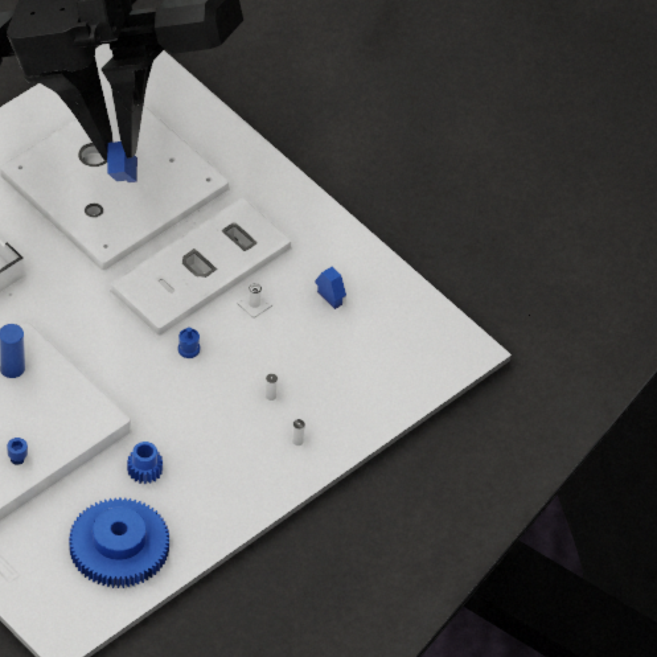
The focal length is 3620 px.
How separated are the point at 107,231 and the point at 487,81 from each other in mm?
305

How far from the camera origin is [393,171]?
2485 millimetres

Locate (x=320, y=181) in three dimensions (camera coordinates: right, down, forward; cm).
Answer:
(-0.5, -10.0, 247.7)

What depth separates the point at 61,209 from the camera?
2429mm

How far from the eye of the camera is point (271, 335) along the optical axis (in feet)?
7.814

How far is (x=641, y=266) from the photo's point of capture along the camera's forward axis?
2.443 metres

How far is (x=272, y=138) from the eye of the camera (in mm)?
2499

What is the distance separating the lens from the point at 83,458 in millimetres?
2305

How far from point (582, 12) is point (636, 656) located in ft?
2.390

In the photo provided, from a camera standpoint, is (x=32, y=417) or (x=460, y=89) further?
(x=460, y=89)

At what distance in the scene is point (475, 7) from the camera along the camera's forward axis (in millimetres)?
2584

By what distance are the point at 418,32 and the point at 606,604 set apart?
0.745m

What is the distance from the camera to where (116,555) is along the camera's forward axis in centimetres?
225.1

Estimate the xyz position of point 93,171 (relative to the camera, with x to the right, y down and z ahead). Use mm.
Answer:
(-159, -106, 2451)

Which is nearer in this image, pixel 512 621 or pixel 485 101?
pixel 485 101

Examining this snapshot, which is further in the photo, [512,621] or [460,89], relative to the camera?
[512,621]

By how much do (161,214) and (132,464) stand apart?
0.686 ft
